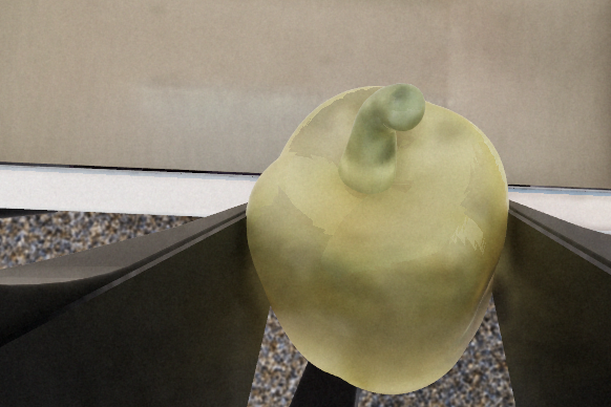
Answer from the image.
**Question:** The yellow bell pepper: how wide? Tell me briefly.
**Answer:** 1.8 inches

